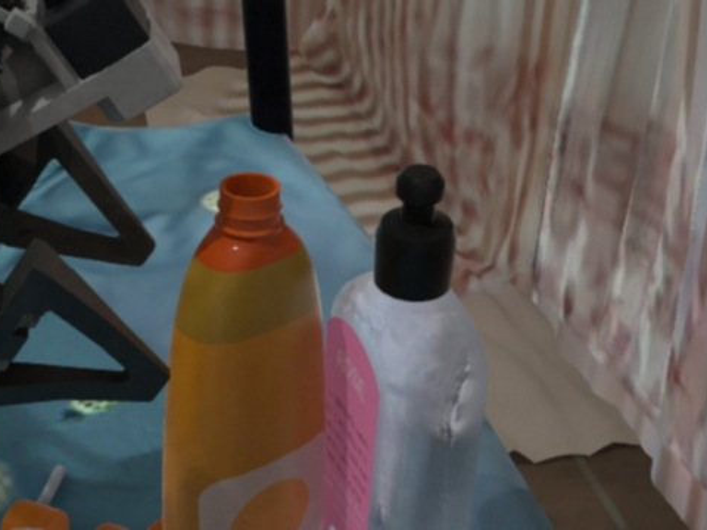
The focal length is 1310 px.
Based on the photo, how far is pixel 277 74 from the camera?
1.001m

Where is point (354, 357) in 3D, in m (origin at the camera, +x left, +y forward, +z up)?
(0.000, 0.560, -0.039)

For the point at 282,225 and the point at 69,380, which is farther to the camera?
the point at 282,225

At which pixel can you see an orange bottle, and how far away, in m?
(233, 301), 0.510 m

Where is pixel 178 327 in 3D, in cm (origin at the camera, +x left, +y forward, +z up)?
(7.0, 52.1, -2.5)

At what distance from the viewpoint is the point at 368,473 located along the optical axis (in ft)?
1.872

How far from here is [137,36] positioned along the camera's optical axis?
17.76 inches

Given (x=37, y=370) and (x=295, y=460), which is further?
(x=295, y=460)

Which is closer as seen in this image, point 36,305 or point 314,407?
point 36,305

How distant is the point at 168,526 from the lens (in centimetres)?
56.6

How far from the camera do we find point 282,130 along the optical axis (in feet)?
3.387

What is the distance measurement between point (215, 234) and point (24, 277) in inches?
3.84

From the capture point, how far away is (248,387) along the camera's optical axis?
530mm

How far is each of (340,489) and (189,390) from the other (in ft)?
0.379

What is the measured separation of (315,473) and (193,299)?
11.8 centimetres

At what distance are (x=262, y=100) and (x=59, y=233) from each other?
47.1 cm

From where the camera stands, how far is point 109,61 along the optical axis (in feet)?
1.489

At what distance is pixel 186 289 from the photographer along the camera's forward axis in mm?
516
